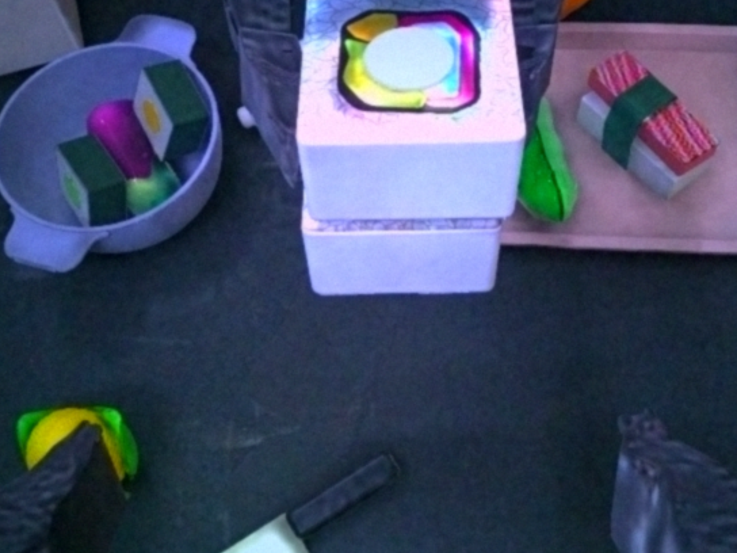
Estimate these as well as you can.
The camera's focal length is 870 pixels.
The dark green block at [100, 182] appears at a camera distance of 44.7cm.
The green toy pea pod at [558, 159] appears at a camera distance of 46.0cm.
Given the point at [163, 274] and the point at [430, 10], the farther one from the lens is the point at [163, 274].
From the lens, the point at [699, 502] is about 9.5cm away.
Relative to the camera, the point at [274, 190] sits at a depth of 49.2cm.
